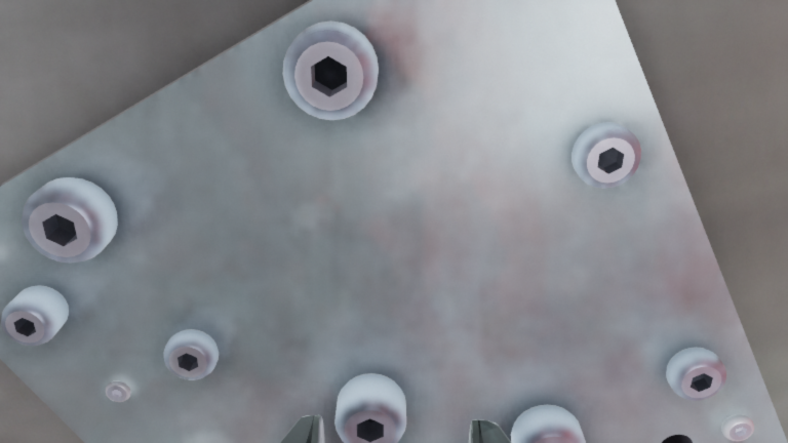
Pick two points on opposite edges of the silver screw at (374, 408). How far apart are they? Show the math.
Physical size ≈ 1.2 cm
Endpoints: (336, 408), (406, 408)
Size in pixels = 406 - 336 = 70 px
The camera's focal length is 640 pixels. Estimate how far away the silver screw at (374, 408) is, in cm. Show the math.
Distance = focal length × physical size / size in pixels = 640 × 1.2 / 70 = 11.0 cm
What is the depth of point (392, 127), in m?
0.092
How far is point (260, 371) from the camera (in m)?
0.110
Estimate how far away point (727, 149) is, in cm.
13.4
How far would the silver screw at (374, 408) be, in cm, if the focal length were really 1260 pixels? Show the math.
Distance = focal length × physical size / size in pixels = 1260 × 1.2 / 70 = 21.6 cm
